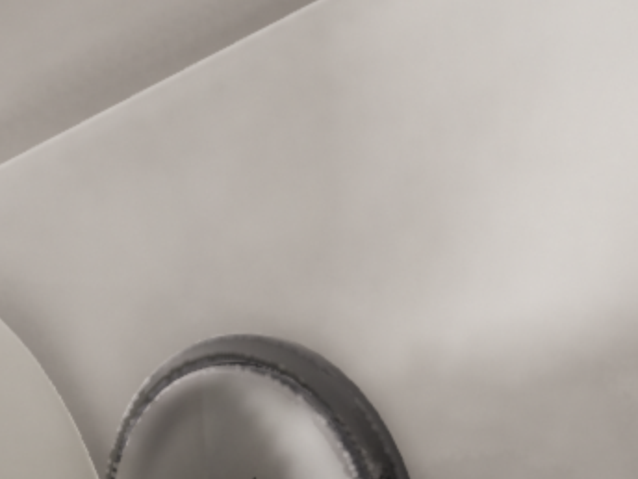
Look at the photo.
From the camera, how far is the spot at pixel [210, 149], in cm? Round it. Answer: Approx. 13 cm
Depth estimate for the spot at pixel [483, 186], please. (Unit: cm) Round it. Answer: Approx. 10 cm
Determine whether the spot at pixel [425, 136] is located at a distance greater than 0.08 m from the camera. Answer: Yes
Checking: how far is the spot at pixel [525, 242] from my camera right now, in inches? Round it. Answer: Approx. 4 in
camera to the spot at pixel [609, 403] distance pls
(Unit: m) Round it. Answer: Approx. 0.09 m
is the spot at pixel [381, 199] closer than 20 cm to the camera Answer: Yes
